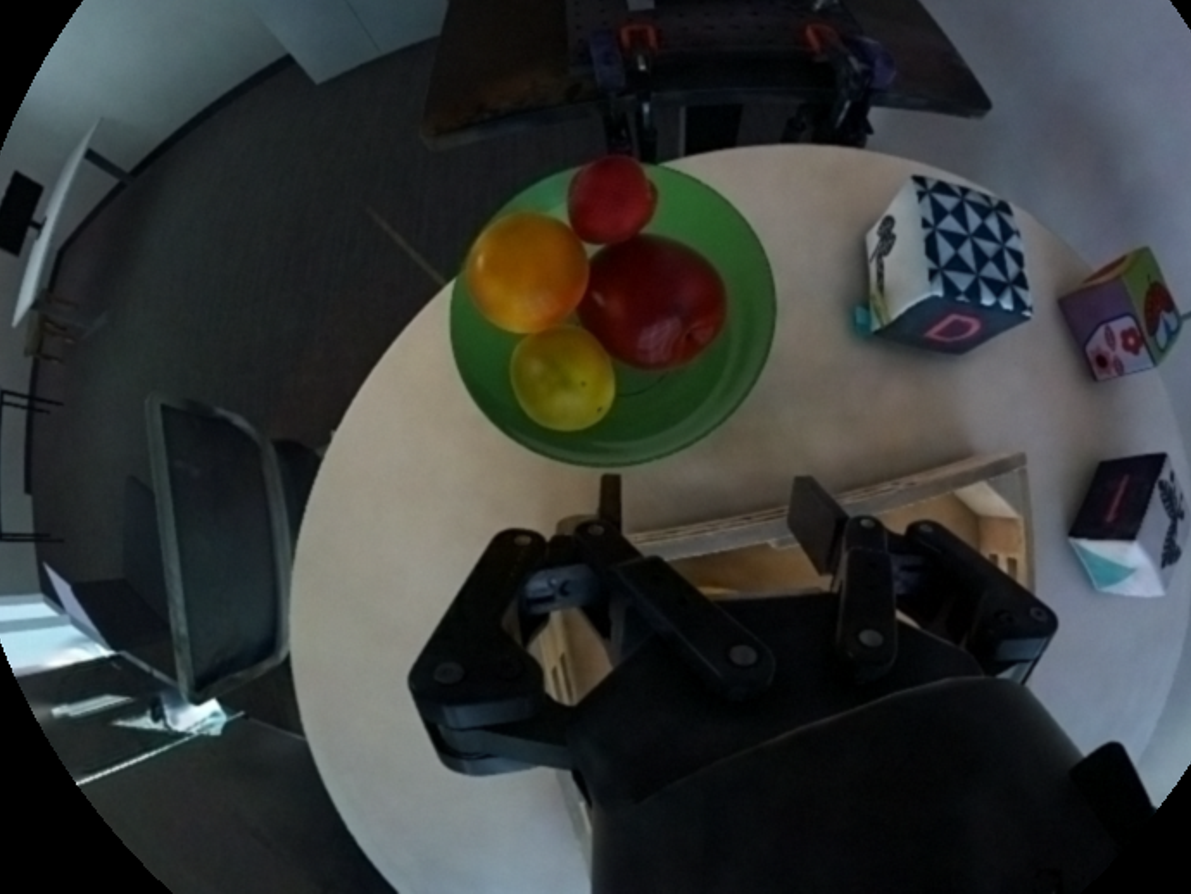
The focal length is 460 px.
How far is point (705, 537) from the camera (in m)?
0.21
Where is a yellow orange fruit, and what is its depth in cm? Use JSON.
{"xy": [530, 256], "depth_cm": 19.1}
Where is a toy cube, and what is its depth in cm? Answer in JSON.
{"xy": [1110, 522], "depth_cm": 19.1}
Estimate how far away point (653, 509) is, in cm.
27.1
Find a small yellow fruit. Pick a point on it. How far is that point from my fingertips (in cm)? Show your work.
Where the fingertips would meet: pixel (705, 496), depth: about 17.2 cm
Small yellow fruit: pixel (554, 356), depth: about 20.8 cm
Forward = object depth - fingertip depth = 20.8 - 17.2 = 3.6 cm
Right of the fingertips: about -6.2 cm
Down from the fingertips: about -5.6 cm
Distance = sqrt(forward^2 + right^2 + down^2) = sqrt(3.6^2 + (-6.2)^2 + (-5.6)^2) = 9.1 cm
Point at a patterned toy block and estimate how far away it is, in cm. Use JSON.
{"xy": [950, 233], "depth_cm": 19.7}
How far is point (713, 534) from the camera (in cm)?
21.2
